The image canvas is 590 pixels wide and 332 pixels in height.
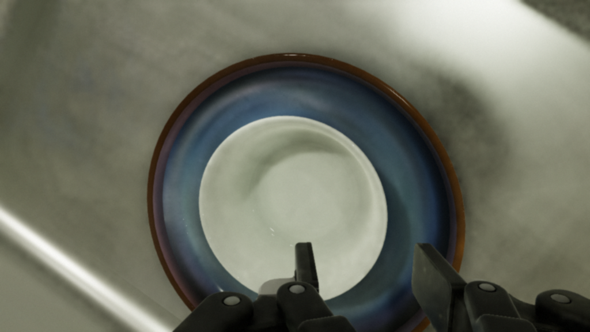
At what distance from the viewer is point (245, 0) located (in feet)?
0.920

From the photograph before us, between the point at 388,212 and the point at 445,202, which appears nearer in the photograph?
the point at 445,202

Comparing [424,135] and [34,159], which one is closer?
[424,135]

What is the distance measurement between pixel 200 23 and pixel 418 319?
25.3 centimetres

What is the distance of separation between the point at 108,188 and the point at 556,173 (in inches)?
13.04

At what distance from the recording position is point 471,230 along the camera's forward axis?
0.275m

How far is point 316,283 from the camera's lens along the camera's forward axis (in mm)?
128

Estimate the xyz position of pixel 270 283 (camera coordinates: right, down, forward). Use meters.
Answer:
(-0.008, 0.038, 0.133)

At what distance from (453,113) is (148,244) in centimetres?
25.9

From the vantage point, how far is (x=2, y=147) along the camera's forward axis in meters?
0.351

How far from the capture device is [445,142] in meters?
0.268

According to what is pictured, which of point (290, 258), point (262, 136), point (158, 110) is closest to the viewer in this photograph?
point (262, 136)

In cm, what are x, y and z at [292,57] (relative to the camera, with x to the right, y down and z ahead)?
(-0.2, -6.6, 24.9)

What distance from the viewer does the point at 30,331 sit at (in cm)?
29.7

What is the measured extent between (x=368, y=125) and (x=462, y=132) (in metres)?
0.061

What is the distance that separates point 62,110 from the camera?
1.087 ft

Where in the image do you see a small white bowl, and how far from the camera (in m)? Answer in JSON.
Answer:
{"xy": [261, 193], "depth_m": 0.293}

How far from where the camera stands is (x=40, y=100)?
33.3 cm
